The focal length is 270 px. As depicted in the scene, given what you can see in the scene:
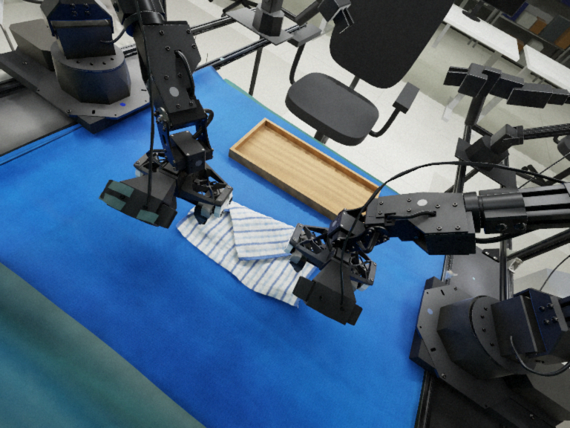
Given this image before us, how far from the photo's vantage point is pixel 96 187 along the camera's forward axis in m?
0.51

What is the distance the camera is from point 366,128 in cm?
138.4

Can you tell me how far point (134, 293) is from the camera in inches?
16.94

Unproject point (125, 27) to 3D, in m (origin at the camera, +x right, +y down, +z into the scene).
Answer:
(-0.174, -0.203, 0.291)

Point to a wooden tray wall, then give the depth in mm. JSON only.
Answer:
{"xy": [330, 214], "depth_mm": 622}

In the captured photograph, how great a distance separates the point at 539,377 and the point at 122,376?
66.9 centimetres

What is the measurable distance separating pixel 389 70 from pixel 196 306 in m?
1.50

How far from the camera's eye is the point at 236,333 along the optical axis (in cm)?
44.1

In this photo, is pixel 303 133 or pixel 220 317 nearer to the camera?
pixel 220 317

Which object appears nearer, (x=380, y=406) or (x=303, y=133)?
(x=380, y=406)

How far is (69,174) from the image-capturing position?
50.7 cm

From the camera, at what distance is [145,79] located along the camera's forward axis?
32.1cm

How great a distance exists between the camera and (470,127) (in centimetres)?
110.6

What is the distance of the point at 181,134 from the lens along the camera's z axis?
1.185 feet

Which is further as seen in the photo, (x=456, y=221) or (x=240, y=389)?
(x=240, y=389)

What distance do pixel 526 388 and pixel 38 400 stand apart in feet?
2.21

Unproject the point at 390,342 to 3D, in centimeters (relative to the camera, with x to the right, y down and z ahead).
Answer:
(20.1, 24.5, 50.8)

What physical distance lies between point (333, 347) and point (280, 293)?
133 mm
